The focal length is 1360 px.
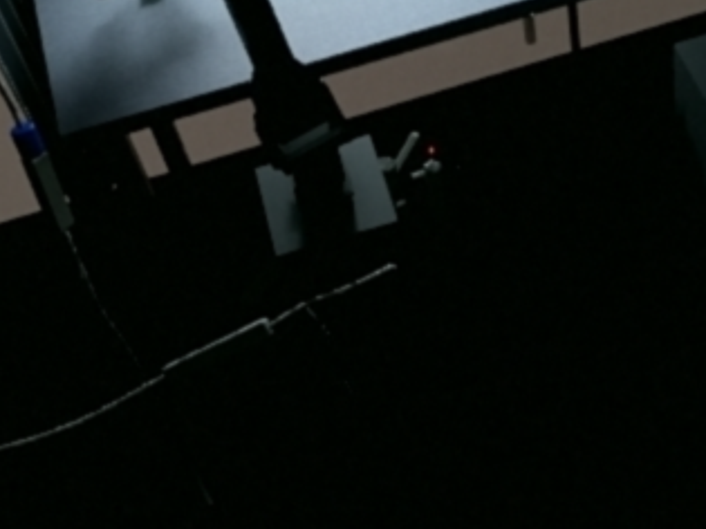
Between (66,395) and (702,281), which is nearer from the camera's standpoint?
(702,281)

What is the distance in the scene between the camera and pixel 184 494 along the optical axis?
222.0 cm

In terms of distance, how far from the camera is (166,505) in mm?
2213

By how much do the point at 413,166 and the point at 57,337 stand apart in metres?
0.74

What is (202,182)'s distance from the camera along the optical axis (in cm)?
265.1

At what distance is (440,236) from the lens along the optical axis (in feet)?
8.06

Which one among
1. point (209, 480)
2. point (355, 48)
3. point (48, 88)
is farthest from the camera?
point (209, 480)

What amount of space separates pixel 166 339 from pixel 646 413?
2.733 ft

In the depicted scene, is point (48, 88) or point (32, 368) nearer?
point (48, 88)

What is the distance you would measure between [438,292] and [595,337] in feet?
0.92

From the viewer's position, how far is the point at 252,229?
2.55 m

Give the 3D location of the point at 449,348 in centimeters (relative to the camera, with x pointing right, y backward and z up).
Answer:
(16.0, -230.6, -14.1)

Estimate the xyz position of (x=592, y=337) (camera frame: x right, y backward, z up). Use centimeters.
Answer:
(38.8, -227.0, -11.9)

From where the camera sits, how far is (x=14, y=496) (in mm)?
2276

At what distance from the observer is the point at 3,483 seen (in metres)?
2.30

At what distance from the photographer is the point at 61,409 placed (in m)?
2.37

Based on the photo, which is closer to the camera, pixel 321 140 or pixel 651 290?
pixel 321 140

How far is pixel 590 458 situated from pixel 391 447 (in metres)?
0.35

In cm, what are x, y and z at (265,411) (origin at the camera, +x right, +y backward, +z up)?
(-14.8, -229.3, -24.8)

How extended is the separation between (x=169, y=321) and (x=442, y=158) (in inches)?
23.51

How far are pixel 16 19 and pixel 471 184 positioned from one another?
3.233 ft

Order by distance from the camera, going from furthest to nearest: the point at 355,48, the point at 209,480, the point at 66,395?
the point at 66,395, the point at 209,480, the point at 355,48

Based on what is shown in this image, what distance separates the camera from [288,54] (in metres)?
1.43
